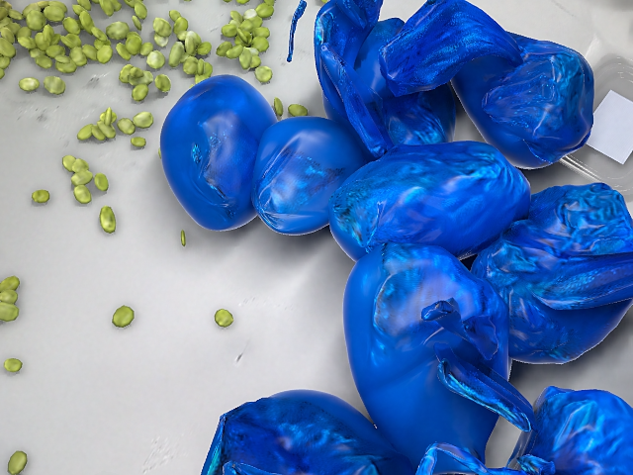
[request] What depth would a depth sensor at the camera report for the bean at pixel <125, 319>, in cm?
[reply] 76.1
[request] What's the distance to the blue bag at pixel <427, 309> from the camera position, in cm?
[reply] 51.3
[request] Depth reading at the spot at pixel <332, 331>, in cm?
[reply] 75.9
[request] Need depth of the spot at pixel <61, 312> from the camera. Report lengths in cm.
[reply] 77.3
[request] Compute the depth of the spot at pixel <57, 54> in camera coordinates. Report lengths in cm.
[reply] 91.0
